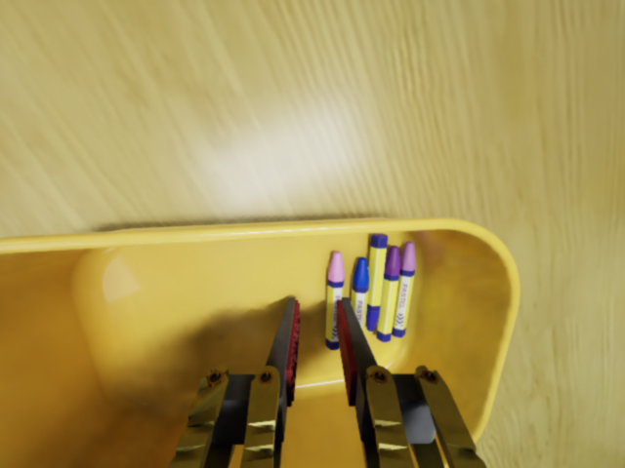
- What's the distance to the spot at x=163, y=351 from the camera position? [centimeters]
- 14.9 centimeters
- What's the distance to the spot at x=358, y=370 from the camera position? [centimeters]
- 9.3 centimeters
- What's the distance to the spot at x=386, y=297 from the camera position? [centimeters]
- 15.4 centimeters
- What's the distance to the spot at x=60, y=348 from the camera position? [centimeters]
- 11.7 centimeters
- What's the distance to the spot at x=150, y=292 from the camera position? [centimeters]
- 13.7 centimeters
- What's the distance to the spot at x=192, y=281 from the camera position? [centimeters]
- 13.9 centimeters
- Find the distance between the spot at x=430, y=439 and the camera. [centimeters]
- 8.6 centimeters
